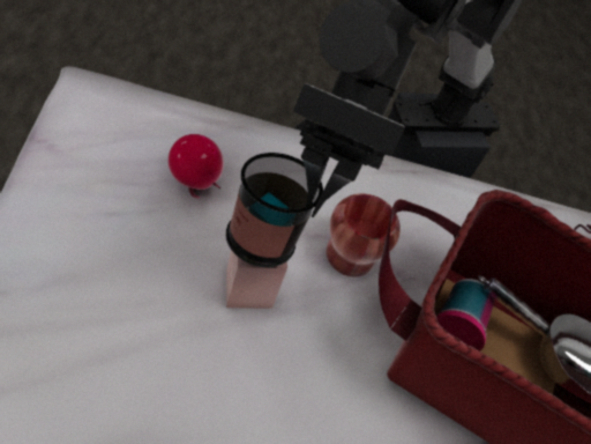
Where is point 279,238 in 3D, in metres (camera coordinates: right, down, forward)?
(-0.017, 0.018, 0.669)

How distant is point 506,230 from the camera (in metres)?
0.829

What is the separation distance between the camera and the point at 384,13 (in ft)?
1.601

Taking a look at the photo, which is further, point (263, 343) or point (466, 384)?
point (263, 343)

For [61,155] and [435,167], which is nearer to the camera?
[61,155]

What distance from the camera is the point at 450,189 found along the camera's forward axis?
103.3 centimetres

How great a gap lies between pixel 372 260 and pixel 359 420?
0.207 metres

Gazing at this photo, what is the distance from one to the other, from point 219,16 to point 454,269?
5.847ft

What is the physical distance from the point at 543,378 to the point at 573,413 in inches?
7.44

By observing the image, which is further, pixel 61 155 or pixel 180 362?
pixel 61 155

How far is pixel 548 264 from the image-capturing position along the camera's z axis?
82.4cm

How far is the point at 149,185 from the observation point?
2.955ft

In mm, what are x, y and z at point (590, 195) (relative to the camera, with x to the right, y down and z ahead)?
(1063, -94, 2211)

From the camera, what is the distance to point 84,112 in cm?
95.9

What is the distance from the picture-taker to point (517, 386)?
0.631m

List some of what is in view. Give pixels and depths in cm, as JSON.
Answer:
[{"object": "silver metal scoop", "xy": [571, 348], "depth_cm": 82.9}, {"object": "reddish-brown rounded vessel", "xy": [367, 230], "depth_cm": 88.2}]

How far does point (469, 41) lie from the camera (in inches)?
32.36

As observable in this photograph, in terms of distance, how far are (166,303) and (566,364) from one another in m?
0.536
